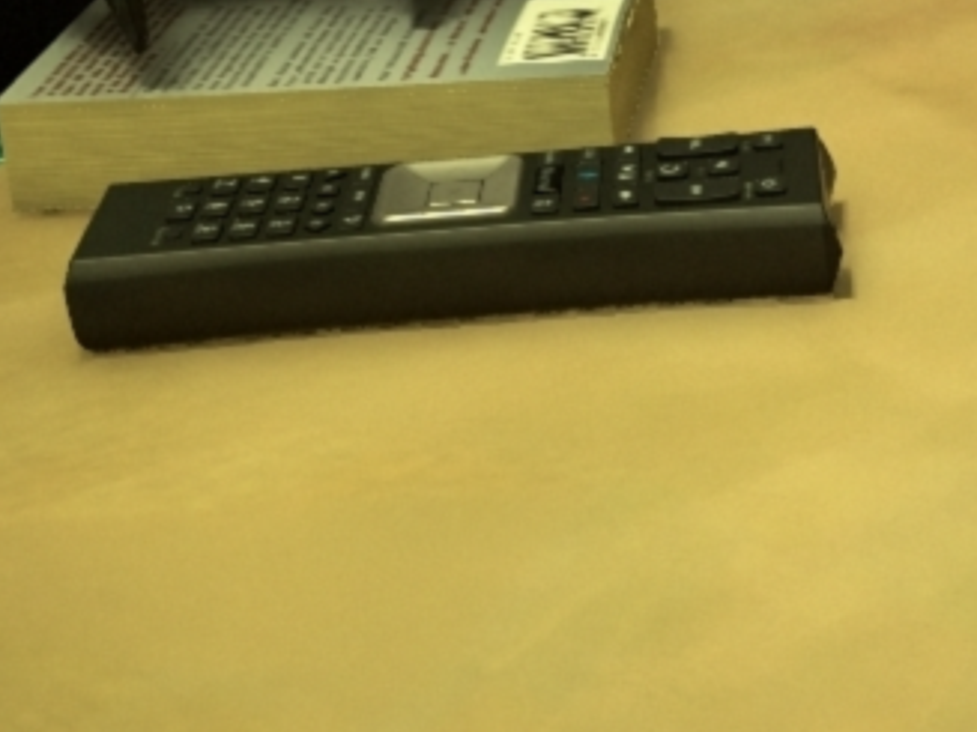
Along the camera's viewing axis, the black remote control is 601 mm out.
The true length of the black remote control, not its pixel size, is 185 mm.
